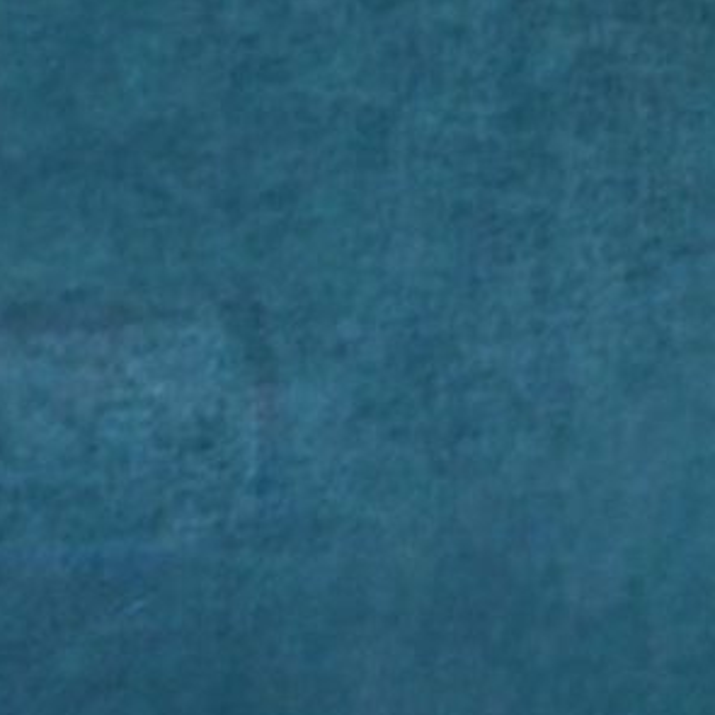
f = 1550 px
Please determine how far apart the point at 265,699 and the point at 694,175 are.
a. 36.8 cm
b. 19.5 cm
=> b. 19.5 cm
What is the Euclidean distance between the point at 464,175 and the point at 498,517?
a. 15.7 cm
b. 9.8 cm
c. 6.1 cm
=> b. 9.8 cm
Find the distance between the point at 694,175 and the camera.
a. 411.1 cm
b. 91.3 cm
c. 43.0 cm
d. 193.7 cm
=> c. 43.0 cm
